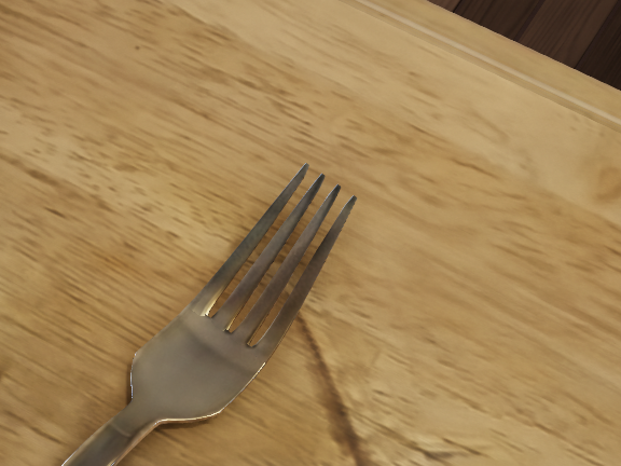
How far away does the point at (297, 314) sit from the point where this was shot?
Approx. 51.7 cm.
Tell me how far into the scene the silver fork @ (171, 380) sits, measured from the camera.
Approx. 51.0 cm.
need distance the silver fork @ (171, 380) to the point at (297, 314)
Approx. 3.6 cm.
